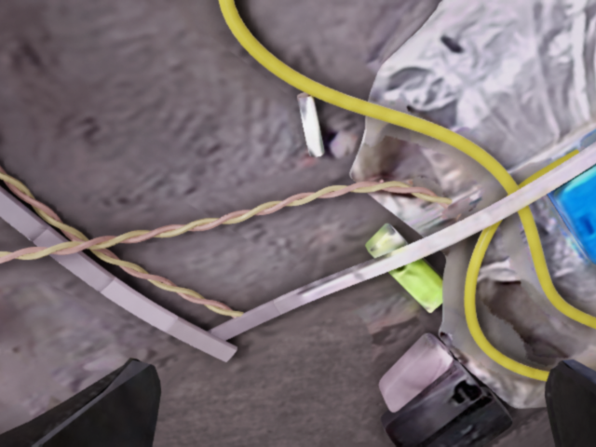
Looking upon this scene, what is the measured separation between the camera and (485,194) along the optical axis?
400mm

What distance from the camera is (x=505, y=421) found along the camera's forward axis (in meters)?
0.490

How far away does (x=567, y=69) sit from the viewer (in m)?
0.369

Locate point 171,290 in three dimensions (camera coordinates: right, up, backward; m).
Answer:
(-0.075, -0.039, -0.396)

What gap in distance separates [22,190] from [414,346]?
0.870 ft

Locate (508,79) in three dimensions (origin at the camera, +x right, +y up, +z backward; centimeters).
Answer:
(11.8, 8.1, -37.0)

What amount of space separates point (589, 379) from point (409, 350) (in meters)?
0.335

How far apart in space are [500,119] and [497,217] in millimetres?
56

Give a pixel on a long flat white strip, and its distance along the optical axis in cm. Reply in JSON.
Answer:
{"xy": [533, 191], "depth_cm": 38.0}

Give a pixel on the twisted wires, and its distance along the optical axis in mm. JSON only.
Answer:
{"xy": [434, 197], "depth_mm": 387}

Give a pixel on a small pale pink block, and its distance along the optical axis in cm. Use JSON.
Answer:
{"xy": [417, 373], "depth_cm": 45.2}

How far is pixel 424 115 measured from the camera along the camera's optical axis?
1.231 feet

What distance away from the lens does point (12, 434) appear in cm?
10.4

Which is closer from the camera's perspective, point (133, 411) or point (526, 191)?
point (133, 411)

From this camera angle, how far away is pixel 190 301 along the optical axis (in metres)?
0.403

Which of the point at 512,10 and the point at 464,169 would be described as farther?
the point at 464,169

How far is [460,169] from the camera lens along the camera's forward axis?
39.0 cm

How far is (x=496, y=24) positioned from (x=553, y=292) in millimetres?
178

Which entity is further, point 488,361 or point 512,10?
point 488,361

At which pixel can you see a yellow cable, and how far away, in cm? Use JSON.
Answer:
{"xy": [473, 271], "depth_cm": 40.5}

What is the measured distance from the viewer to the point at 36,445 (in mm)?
97
